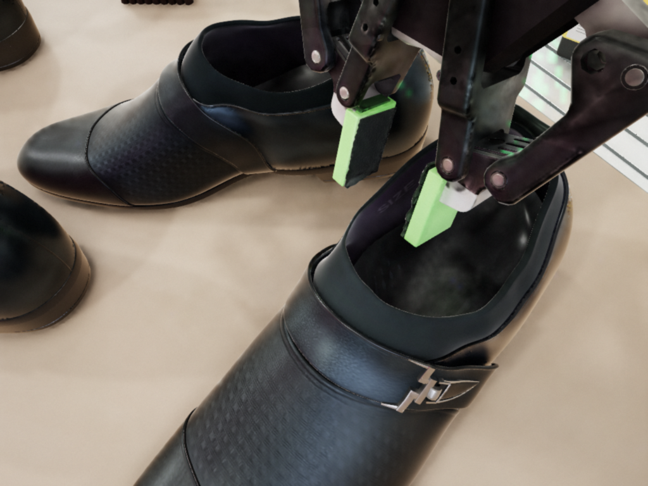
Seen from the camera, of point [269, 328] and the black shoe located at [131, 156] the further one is the black shoe located at [131, 156].
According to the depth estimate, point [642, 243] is 27.2 centimetres from the camera.
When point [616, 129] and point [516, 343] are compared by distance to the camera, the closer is point [616, 129].
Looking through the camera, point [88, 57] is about 41.2 centimetres away.
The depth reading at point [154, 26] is 42.3 centimetres.
